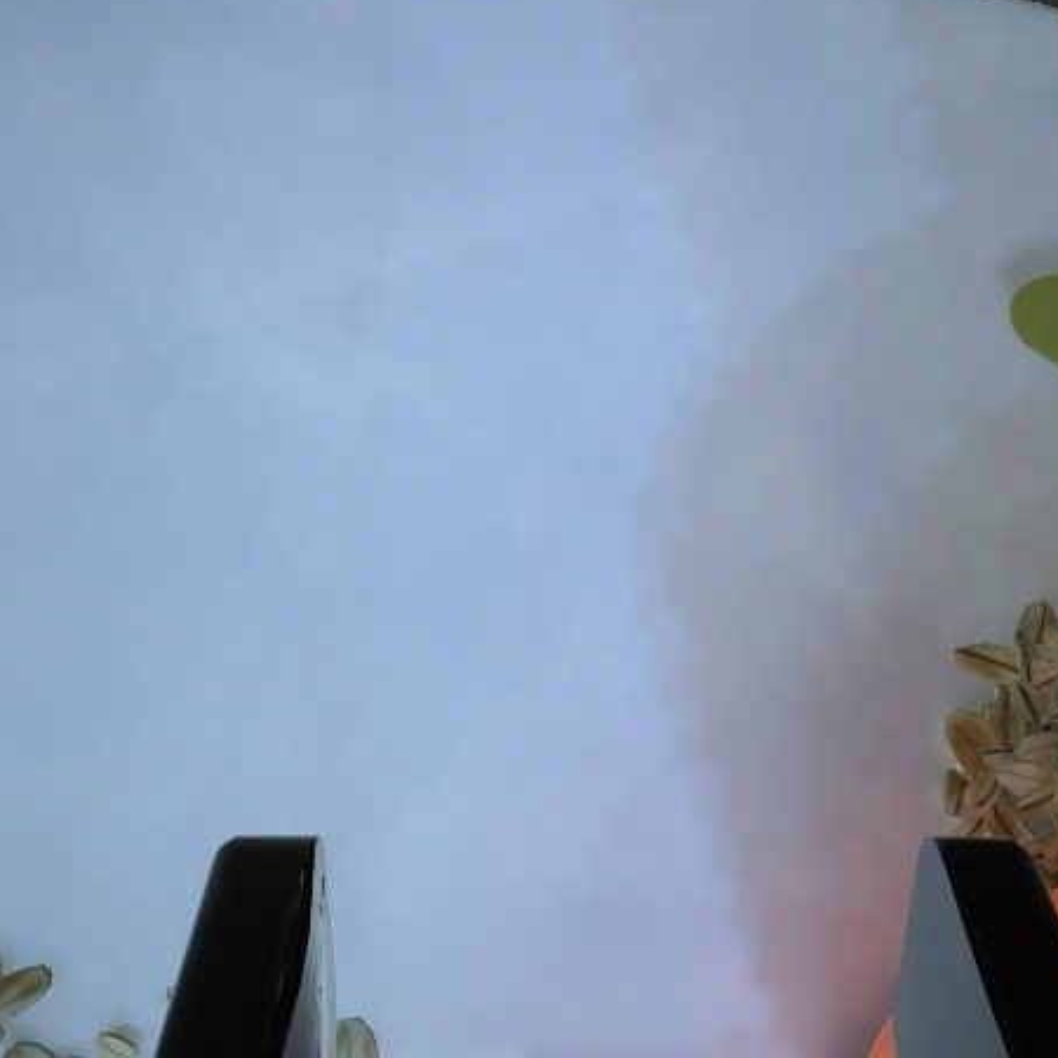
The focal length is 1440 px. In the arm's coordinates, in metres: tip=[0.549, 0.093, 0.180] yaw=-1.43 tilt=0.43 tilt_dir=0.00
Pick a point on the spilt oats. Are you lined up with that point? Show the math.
Spilt oats: pixel (1049, 753)
Spot straight below the gripper: (518, 651)
Offset right in the image: about 0.081 m
Offset up in the image: about -0.017 m
Image right, in the arm's axes = (cos(yaw), sin(yaw)) = (cos(-1.43), sin(-1.43)) = (0.140, -0.990)
Image up, in the arm's axes = (-sin(yaw), cos(yaw)) = (0.990, 0.140)
Move = offset right * image right + offset up * image up = 0.081 * (0.140, -0.990) + (-0.017) * (0.990, 0.140) = (-0.005, -0.083) m
New position = tip + move = (0.549, 0.093) + (-0.005, -0.083) = (0.544, 0.010) m
Distance to move = sqrt((-0.005)^2 + (-0.083)^2) = 0.083 m
Lined up (within 0.02 m)? 0.083 >= 0.02, so no
